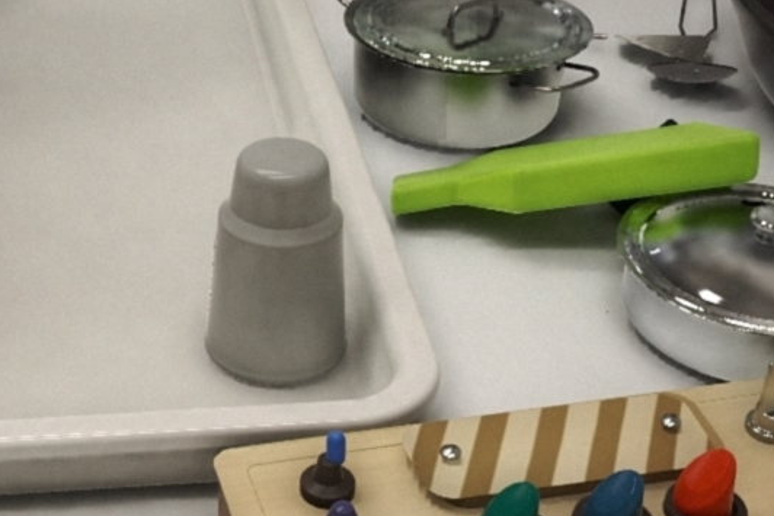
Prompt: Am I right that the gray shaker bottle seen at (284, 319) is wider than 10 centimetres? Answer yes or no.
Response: no

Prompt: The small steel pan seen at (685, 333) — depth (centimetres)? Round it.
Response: 52 centimetres

